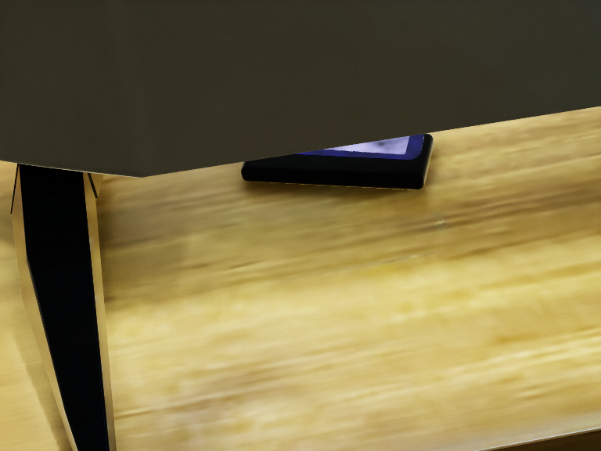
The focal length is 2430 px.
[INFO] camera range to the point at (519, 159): 41.0 in
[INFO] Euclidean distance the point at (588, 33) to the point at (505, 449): 6.5 in
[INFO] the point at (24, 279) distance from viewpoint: 38.7 in
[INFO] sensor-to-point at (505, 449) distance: 36.3 in
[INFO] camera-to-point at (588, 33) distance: 37.0 in
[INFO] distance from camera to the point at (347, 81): 37.1 in
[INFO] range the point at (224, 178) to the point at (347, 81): 5.0 in
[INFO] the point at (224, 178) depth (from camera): 41.4 in
